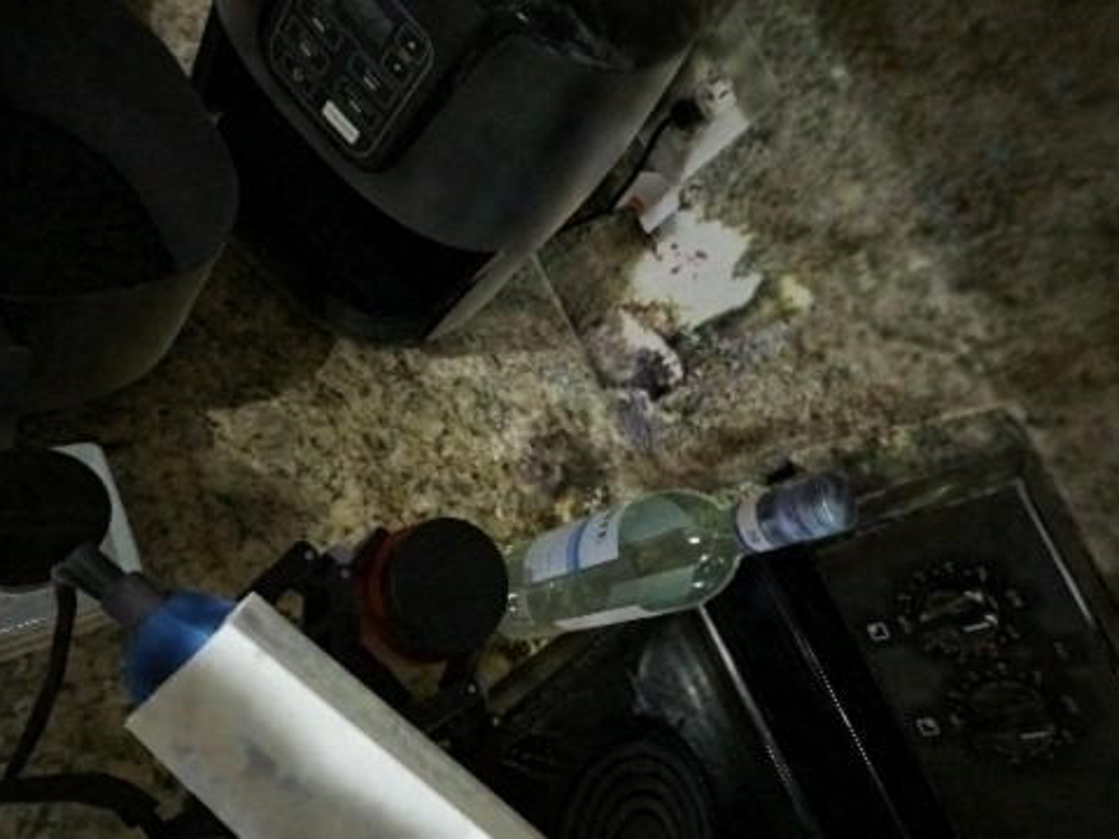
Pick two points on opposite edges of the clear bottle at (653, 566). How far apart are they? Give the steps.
Actual size ≈ 7.1 cm
Edges: (639, 496), (663, 612)
Size in pixels = √((663 - 639)² + (612 - 496)²) = 118 px
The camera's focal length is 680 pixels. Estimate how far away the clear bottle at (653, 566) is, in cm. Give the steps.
Distance = focal length × actual size / size in pixels = 680 × 7.1 / 118 = 40.9 cm
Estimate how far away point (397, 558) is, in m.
0.323
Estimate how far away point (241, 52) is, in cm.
38.1
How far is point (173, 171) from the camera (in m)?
0.431
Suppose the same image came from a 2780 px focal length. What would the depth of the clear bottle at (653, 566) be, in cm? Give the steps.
Distance = focal length × actual size / size in pixels = 2780 × 7.1 / 118 = 167.3 cm
